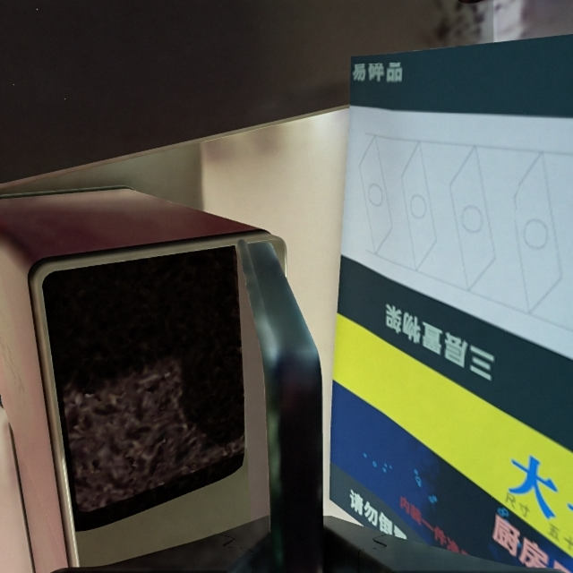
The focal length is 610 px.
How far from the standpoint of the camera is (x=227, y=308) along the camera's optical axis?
0.261 metres

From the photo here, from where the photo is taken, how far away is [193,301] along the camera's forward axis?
25.3 cm

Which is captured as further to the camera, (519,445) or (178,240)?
(519,445)

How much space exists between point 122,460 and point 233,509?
0.053 m

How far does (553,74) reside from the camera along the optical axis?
263mm

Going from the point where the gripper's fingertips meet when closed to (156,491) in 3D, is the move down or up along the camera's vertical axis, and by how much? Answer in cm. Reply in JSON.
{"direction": "down", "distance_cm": 2.7}

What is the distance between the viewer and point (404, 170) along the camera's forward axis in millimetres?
372

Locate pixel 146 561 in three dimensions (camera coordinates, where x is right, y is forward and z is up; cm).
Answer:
(-2.1, 9.2, -4.2)

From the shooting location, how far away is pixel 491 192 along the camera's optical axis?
12.08 inches

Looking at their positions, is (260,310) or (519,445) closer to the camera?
(260,310)

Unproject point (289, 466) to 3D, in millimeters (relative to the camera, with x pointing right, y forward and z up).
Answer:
(1, 118, -35)

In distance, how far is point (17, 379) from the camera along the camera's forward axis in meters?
0.259

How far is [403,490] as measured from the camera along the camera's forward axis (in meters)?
0.436

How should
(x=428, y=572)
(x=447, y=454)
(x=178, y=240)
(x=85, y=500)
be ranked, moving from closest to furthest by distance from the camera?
(x=428, y=572), (x=178, y=240), (x=85, y=500), (x=447, y=454)

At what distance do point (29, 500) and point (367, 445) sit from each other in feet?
0.801

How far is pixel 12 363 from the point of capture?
10.38 inches

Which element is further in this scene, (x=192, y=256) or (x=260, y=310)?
(x=192, y=256)

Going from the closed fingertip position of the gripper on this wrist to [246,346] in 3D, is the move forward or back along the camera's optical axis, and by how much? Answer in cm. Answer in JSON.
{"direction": "forward", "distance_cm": 5.3}

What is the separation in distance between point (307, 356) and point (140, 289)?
0.460ft

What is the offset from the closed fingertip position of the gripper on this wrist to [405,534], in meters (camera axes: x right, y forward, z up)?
(0.083, 0.290, -0.120)

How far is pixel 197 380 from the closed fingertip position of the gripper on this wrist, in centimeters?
11.6

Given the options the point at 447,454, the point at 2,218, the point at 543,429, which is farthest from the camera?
the point at 447,454

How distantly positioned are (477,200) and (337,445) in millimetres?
265

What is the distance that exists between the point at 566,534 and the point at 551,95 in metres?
0.209

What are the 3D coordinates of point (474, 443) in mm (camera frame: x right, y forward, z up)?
(109, 351, -91)

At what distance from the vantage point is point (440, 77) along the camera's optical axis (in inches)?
12.97

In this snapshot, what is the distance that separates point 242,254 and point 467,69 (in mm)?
200
